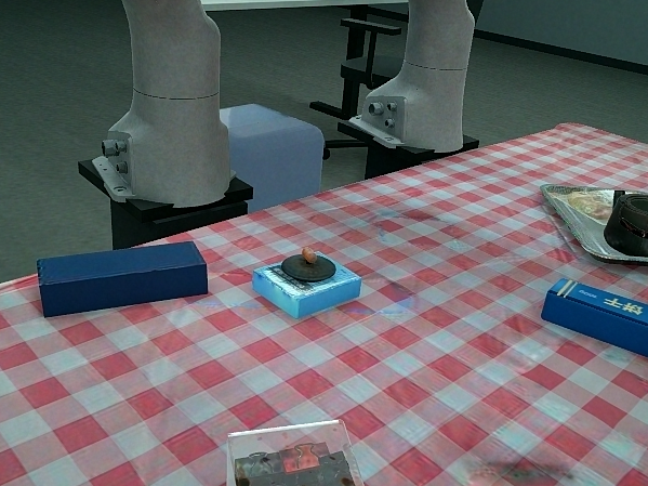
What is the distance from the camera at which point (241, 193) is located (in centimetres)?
97.9

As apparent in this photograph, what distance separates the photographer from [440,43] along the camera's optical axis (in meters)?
1.15

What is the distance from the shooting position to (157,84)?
2.832 ft

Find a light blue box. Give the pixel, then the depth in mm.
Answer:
[327, 292], 726 mm

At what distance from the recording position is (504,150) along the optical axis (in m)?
1.29

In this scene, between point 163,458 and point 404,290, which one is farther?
point 404,290

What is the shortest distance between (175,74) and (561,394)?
0.57 meters

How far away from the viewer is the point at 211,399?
0.59 m

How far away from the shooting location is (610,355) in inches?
27.58

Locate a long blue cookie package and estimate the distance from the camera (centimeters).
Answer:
[618, 317], 70.0 centimeters

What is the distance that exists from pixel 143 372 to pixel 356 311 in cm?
23.2

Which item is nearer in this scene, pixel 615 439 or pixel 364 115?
pixel 615 439

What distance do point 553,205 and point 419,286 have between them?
329mm

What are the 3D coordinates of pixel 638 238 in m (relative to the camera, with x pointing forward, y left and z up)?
(0.892, -0.401, 0.006)

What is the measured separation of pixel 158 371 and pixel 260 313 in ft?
0.44

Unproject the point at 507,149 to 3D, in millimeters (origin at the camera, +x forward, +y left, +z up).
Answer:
(1296, -341, 172)

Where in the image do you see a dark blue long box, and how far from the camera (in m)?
(92,294), 0.689 m

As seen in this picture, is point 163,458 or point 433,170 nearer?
point 163,458

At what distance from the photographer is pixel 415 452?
552 mm

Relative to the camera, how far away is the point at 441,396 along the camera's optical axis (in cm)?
61.9
